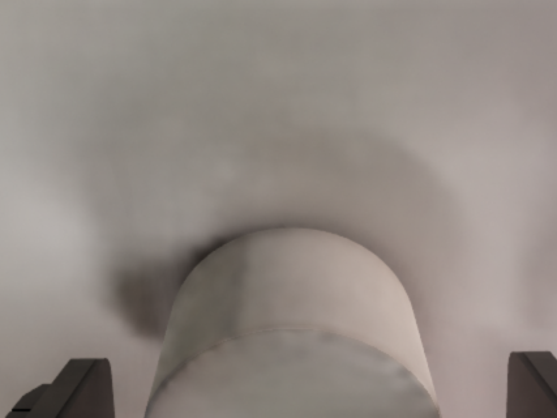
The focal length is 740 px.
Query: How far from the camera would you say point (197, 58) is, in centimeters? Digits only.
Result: 13.9
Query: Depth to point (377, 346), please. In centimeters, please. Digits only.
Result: 12.1
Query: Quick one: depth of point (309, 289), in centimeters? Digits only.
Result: 13.0
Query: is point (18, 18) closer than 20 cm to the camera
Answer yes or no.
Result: yes
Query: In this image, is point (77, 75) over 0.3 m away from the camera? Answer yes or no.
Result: no
